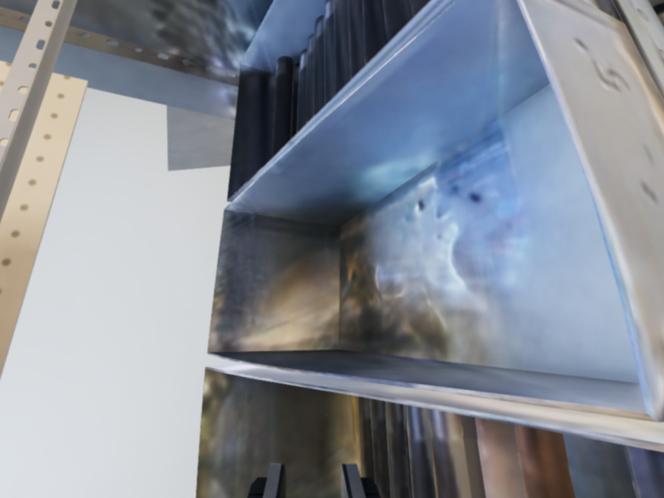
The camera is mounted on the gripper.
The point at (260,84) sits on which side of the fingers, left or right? left
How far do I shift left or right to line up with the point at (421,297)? right 74 millimetres
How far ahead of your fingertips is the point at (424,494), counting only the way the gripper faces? about 41 millimetres
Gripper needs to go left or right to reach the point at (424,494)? right
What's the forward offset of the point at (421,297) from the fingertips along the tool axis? about 76 millimetres
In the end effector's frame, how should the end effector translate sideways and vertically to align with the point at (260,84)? left 58 millimetres; up 297 millimetres
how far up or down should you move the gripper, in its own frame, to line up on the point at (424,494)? down 25 millimetres
